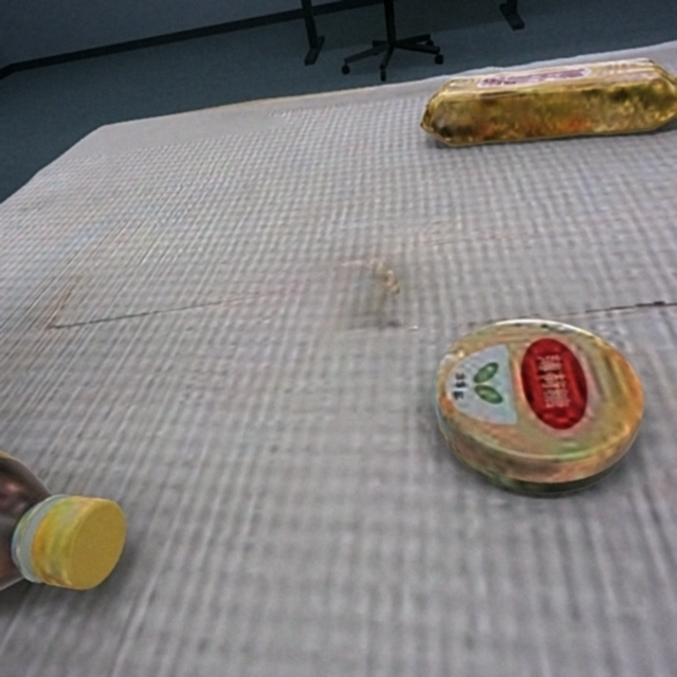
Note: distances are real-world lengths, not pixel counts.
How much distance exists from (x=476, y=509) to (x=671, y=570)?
64 mm

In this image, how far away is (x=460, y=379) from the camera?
216 mm

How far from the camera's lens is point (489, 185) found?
379 millimetres

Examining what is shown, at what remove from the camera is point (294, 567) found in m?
0.19

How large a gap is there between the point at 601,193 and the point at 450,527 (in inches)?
10.36

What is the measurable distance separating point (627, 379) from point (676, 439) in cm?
3.2

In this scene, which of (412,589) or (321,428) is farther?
(321,428)

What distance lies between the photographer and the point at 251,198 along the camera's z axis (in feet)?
1.43

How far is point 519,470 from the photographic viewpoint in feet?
0.61

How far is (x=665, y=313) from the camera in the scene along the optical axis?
25.5cm

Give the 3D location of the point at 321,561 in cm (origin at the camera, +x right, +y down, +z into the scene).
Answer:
(-0.7, 8.3, 19.3)

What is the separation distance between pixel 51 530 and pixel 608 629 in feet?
0.60

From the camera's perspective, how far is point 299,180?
444 millimetres

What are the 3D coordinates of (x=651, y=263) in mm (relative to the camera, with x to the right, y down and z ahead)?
(172, -41, 284)

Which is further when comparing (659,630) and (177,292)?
(177,292)

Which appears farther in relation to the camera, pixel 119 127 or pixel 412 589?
pixel 119 127

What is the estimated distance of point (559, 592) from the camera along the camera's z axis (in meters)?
0.17
